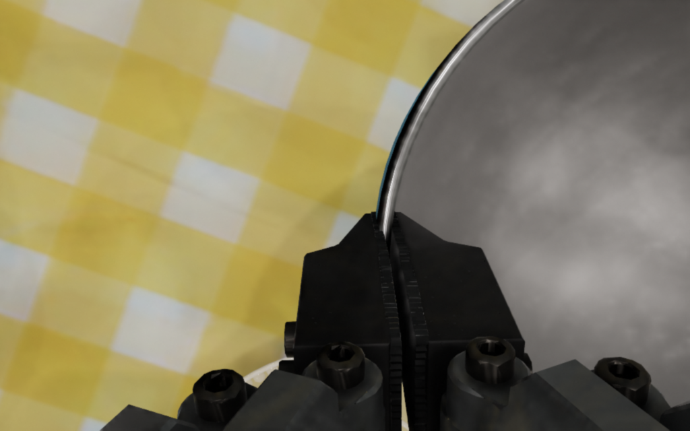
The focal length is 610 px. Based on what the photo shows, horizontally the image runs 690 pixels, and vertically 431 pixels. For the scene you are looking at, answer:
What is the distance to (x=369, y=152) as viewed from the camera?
228 millimetres

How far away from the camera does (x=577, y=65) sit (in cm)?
15.8

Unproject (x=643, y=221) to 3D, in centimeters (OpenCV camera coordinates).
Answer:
(8.7, 0.2, 17.8)

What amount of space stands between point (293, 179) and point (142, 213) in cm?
5.6

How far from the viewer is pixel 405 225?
11.8cm

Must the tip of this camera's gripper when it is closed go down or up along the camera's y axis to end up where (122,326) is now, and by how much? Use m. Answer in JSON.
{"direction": "down", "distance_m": 0.040}

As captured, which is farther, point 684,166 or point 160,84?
point 160,84

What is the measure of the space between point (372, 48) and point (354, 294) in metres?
0.155

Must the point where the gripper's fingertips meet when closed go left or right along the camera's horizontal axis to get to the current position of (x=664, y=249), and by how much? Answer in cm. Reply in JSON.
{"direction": "right", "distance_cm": 8.4}

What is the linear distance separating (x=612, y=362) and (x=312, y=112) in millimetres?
174

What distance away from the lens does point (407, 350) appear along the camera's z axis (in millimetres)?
88

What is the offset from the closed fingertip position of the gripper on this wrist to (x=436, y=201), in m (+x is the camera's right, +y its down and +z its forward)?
(0.016, -0.005, 0.025)

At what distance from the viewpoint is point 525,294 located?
0.178 metres

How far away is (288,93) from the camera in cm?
22.3

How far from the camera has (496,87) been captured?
154 millimetres

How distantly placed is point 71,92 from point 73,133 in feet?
0.046

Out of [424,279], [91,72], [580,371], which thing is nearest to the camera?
[580,371]

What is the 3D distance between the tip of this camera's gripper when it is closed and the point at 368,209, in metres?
0.094

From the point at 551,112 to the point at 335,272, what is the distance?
4.03 inches

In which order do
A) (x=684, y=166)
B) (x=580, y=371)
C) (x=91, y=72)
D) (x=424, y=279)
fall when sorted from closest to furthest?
(x=580, y=371) < (x=424, y=279) < (x=684, y=166) < (x=91, y=72)

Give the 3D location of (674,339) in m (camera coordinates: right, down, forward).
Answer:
(0.091, 0.034, 0.169)

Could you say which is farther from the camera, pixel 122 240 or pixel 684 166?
pixel 122 240

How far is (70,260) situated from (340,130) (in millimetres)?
109

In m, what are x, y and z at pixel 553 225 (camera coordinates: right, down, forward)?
(0.062, 0.003, 0.182)

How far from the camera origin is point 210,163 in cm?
22.3

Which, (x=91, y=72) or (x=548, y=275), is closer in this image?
(x=548, y=275)

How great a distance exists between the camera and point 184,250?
226mm
